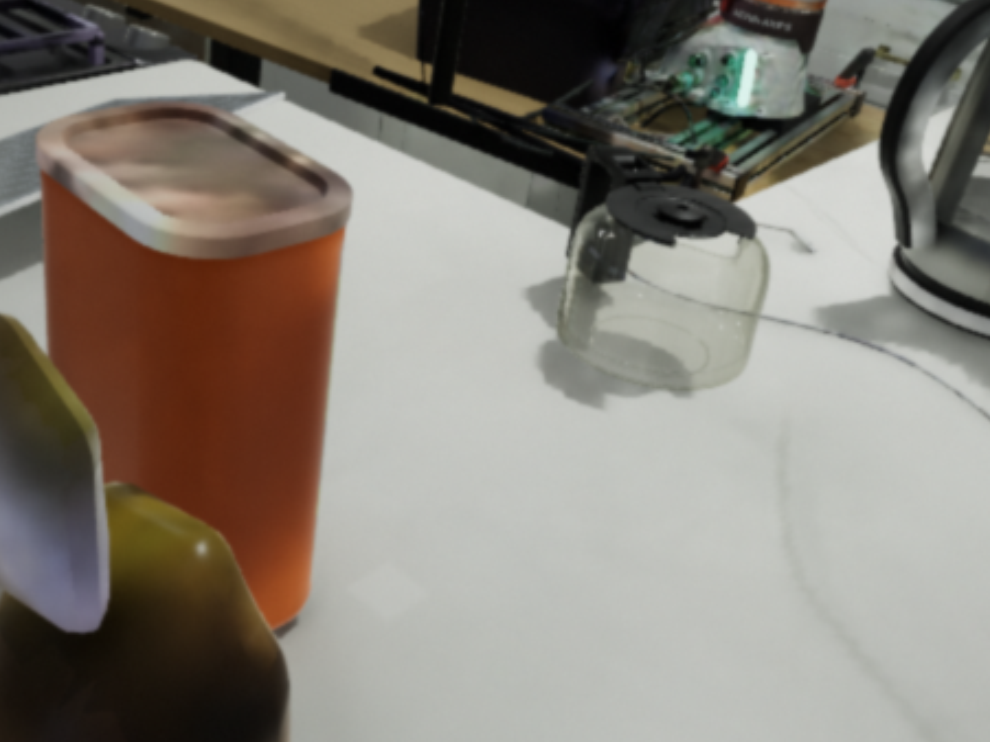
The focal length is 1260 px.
Edge to edge, the coffee jar spans 12.4 cm.
The estimated depth of the coffee jar from the camera is 74.8 cm.
